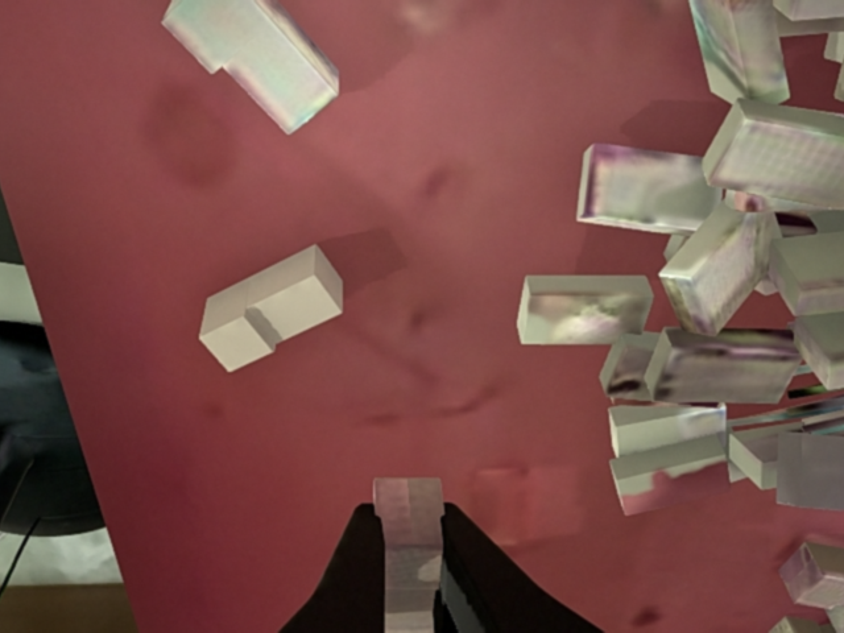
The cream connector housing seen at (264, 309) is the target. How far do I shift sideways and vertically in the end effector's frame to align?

Left by 2.3 cm, up by 2.2 cm

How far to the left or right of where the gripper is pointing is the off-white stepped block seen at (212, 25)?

Left by 2.7 cm

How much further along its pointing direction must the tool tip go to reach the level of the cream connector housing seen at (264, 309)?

About 3.3 cm

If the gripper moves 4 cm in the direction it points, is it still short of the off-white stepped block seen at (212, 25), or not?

No

